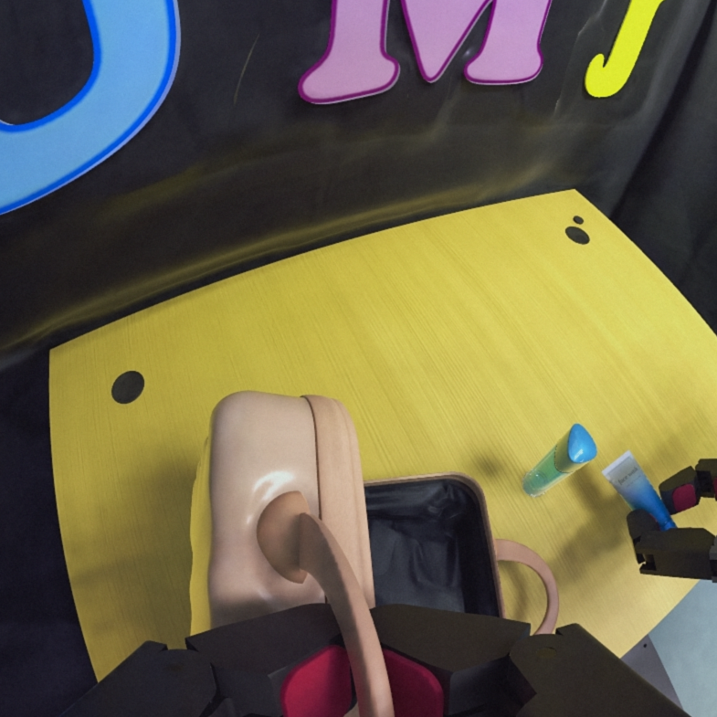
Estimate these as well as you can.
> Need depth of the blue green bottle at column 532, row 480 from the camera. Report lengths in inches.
18.1in
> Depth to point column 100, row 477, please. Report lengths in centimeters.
48.4cm
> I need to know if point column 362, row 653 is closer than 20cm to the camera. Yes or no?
yes
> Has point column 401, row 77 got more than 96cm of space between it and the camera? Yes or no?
no
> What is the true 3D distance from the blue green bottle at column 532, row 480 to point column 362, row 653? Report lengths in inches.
16.6in
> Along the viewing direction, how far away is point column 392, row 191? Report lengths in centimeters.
58.5cm
